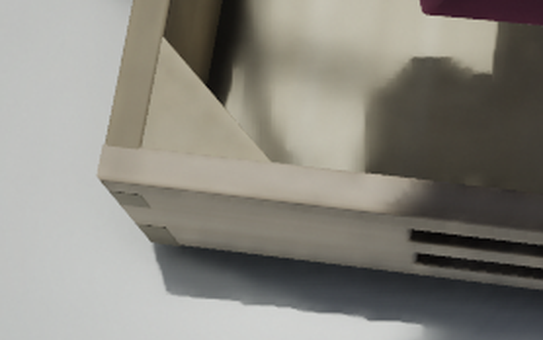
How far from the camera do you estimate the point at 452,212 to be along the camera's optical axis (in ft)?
1.144

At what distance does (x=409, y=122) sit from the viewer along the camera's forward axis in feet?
1.335

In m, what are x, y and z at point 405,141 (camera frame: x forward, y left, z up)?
(0.405, -0.033, 0.007)

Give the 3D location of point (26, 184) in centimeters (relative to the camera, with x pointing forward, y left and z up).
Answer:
(42.3, 6.3, -0.4)

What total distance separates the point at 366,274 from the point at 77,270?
0.074 metres

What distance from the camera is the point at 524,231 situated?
346mm

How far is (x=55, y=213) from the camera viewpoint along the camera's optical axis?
1.376 feet

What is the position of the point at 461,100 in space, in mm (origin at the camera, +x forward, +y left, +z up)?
(407, -48, 17)

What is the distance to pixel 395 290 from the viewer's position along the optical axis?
40.0 centimetres

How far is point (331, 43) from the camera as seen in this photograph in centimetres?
41.6

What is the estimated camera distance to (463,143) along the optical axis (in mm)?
403

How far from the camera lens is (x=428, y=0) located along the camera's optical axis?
0.331m

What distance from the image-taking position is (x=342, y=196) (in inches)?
13.90
